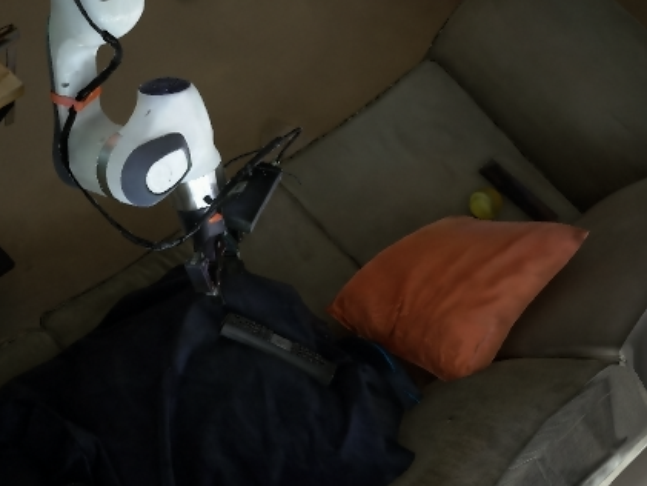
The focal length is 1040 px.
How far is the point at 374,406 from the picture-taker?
154.2 cm

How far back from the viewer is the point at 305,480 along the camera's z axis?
1.45 m

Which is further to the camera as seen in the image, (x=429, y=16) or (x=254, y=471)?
(x=429, y=16)

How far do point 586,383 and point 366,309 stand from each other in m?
0.41

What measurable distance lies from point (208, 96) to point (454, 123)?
2.487 feet

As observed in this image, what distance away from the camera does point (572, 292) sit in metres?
1.78

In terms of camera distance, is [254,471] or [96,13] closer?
[96,13]

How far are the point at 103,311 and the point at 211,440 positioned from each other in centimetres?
43.1

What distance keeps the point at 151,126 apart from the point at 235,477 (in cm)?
50.8

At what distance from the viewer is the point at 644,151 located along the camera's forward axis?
2100 mm

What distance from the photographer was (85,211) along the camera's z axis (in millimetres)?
2422

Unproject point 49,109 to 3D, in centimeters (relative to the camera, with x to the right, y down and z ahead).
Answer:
(-67.3, -32.7, 253.9)

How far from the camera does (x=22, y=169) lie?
243.2 centimetres

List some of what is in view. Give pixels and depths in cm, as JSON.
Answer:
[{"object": "remote control", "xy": [251, 337], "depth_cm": 158.3}, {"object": "orange pillow", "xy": [421, 292], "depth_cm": 178.1}]

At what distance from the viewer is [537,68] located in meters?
2.17

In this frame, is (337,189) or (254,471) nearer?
(254,471)

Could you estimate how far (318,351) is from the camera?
1.65 meters

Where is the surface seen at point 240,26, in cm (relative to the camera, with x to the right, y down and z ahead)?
(-22.8, -59.3, 284.6)
